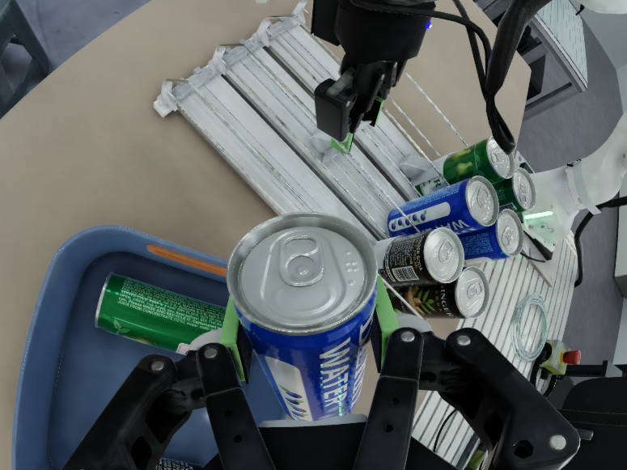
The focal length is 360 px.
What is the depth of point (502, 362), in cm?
9.2
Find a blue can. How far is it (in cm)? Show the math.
Pixel: (329, 275)
Edge pixels: (237, 316), (372, 316)
Span in pixels = 372 − 237 = 135 px
Real span ≈ 4.5 cm
Distance from the camera = focal length × real span ÷ span in pixels = 360 × 4.5 ÷ 135 = 12.0 cm
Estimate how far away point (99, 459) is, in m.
0.067
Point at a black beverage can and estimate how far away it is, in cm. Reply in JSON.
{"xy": [417, 261], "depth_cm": 30.8}
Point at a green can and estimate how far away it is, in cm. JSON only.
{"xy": [163, 308], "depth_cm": 26.6}
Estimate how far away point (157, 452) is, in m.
0.090
